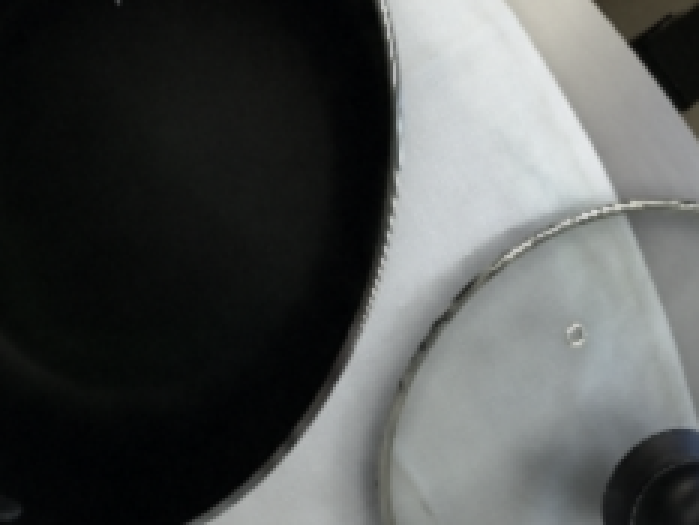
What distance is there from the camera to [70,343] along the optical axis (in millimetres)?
237

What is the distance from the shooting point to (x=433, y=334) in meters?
0.22

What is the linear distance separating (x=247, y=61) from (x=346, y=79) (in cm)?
4.2

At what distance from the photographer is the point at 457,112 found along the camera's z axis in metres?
0.22

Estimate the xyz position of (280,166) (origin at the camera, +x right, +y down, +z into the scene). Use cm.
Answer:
(-2.8, -3.9, 22.2)

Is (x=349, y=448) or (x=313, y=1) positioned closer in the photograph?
(x=313, y=1)

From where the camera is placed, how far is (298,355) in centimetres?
21.6

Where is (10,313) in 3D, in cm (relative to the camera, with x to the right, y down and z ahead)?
(-16.5, 2.2, 23.8)

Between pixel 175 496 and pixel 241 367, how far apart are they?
7.6 centimetres

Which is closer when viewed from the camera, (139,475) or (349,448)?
(139,475)

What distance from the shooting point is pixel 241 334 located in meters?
0.23

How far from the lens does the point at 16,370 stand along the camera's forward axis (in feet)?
0.77

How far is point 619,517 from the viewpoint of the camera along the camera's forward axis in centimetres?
19.5

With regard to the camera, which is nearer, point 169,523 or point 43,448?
point 169,523

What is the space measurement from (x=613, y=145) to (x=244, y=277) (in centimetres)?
16.5

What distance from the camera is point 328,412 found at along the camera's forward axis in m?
0.23

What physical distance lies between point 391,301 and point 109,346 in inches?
5.04
